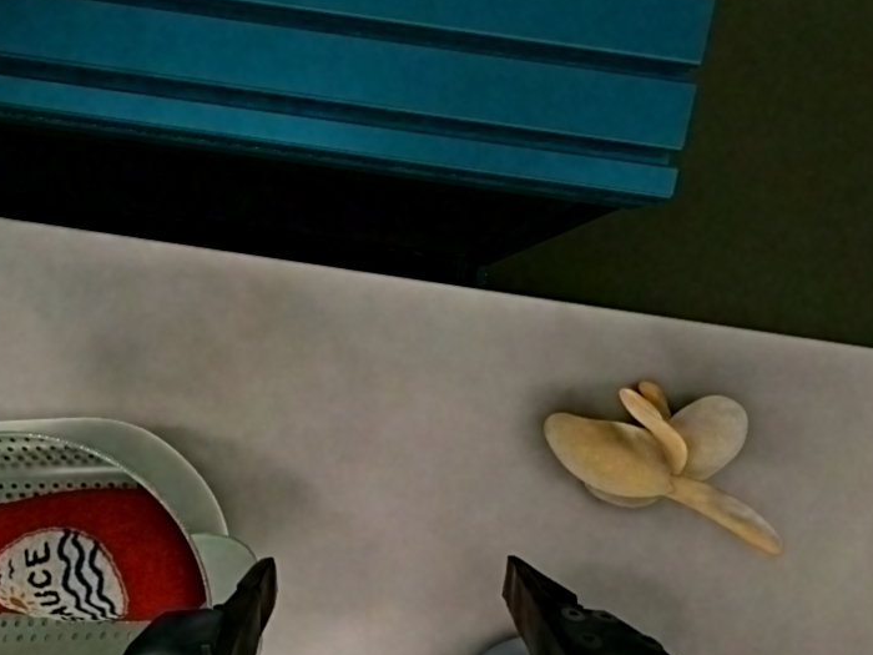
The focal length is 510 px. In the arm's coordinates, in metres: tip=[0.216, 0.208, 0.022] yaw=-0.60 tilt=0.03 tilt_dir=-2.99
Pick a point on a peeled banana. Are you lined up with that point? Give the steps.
Peeled banana: pixel (635, 464)
Spot straight below the gripper: (382, 469)
Offset right in the image ~ 0.138 m
Offset up in the image ~ 0.017 m
Image right, in the arm's axes = (cos(yaw), sin(yaw)) = (cos(-0.60), sin(-0.60)) = (0.825, -0.565)
Image up, in the arm's axes = (-sin(yaw), cos(yaw)) = (0.565, 0.825)
Move = offset right * image right + offset up * image up = 0.138 * (0.825, -0.565) + 0.017 * (0.565, 0.825) = (0.123, -0.064) m
Target = tip + move = (0.216, 0.208) + (0.123, -0.064) = (0.339, 0.144) m
Length of the move = sqrt(0.123**2 + (-0.064)**2) = 0.139 m
Lined up (within 0.02 m)? 0.139 >= 0.02, so no
